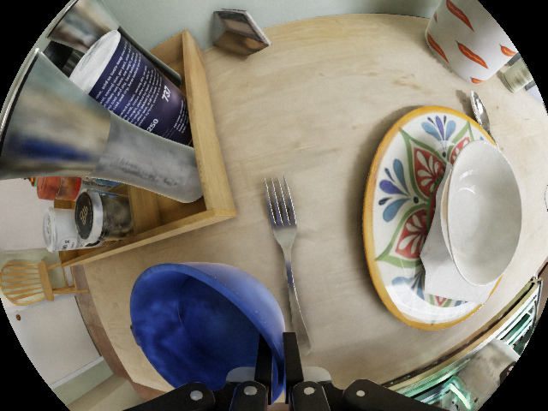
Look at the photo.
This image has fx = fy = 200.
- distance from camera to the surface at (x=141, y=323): 4 inches
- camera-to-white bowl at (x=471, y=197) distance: 6 inches
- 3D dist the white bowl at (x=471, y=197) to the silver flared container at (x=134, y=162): 13 inches
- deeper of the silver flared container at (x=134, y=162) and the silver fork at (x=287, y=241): the silver fork
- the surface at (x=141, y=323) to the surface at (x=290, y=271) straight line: 5 inches
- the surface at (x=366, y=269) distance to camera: 7 inches
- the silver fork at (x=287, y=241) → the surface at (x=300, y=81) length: 7 inches
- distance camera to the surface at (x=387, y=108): 7 inches
